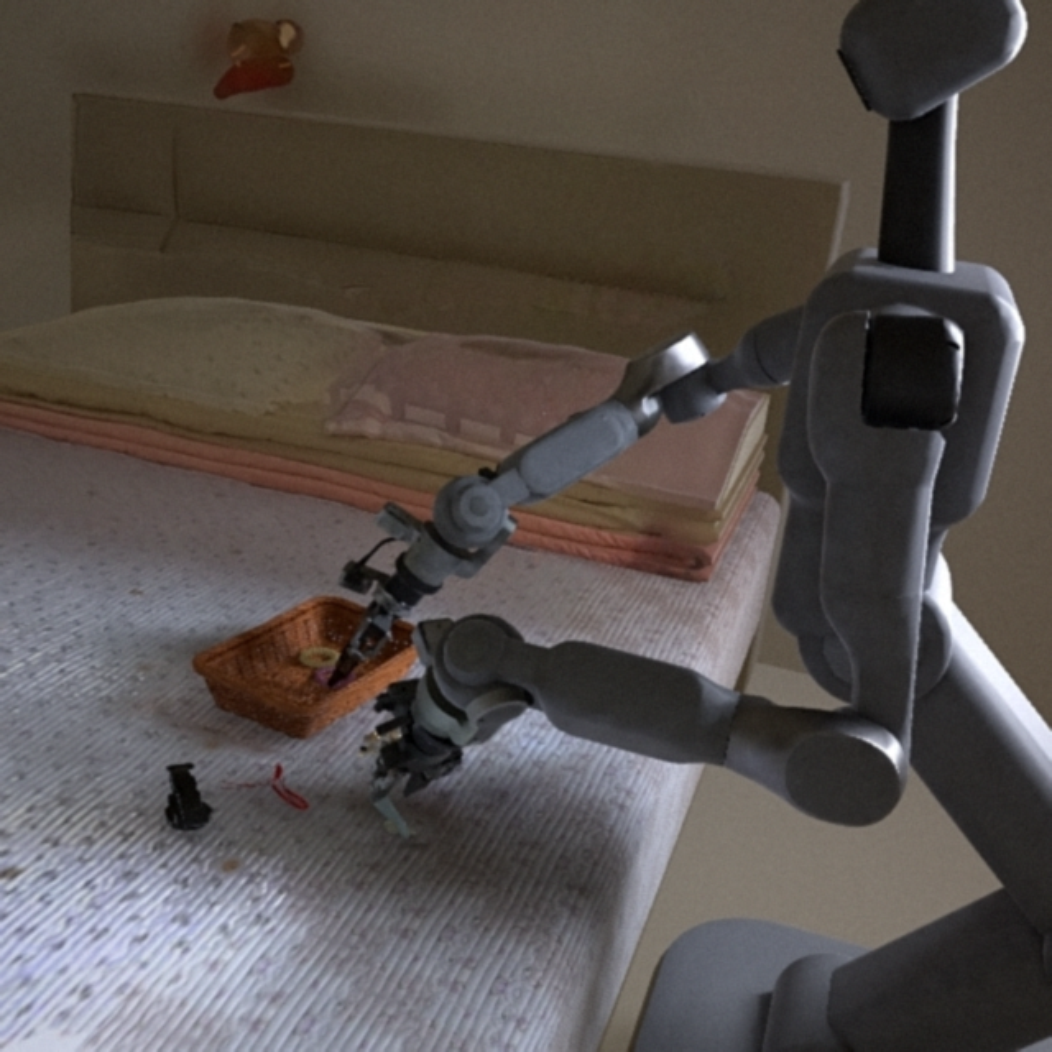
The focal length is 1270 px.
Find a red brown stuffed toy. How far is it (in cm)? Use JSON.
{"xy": [268, 64], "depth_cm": 297.0}
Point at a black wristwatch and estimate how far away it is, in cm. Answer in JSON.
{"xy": [191, 806], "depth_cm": 136.3}
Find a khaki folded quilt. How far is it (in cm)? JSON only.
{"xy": [104, 398], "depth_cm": 252.0}
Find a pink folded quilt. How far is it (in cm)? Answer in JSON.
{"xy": [125, 434], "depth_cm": 252.3}
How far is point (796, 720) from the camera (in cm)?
111.6
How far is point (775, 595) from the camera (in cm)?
132.5
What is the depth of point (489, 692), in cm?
118.8
